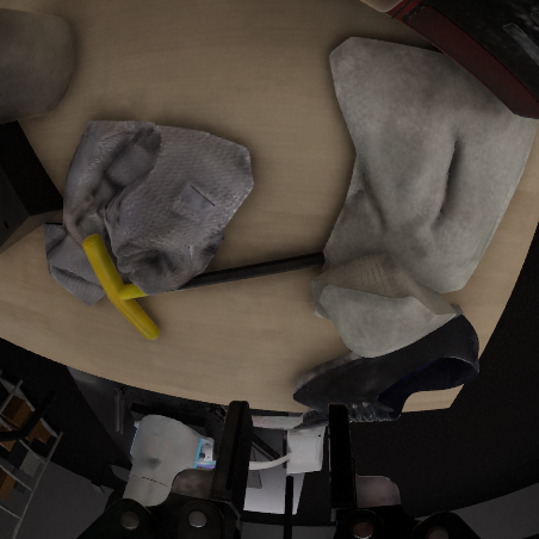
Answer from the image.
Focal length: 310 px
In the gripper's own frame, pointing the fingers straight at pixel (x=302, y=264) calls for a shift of 0.1 cm left and 2.6 cm down.
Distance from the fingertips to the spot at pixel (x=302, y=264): 16.0 cm.
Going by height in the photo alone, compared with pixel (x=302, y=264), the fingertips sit lower.
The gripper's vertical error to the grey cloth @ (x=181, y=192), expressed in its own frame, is 4.4 cm up.
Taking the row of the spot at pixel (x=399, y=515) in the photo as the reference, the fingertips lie above it.
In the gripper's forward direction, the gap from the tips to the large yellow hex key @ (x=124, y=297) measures 14.4 cm.
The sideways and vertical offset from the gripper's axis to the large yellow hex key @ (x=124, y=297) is 17.3 cm left and 5.9 cm down.
